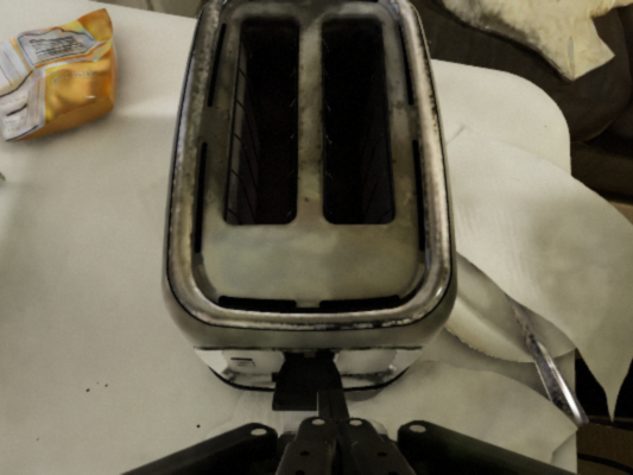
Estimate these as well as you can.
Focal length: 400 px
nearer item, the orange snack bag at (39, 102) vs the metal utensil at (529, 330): The metal utensil.
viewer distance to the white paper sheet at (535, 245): 0.360m.
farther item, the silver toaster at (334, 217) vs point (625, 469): Point (625, 469).
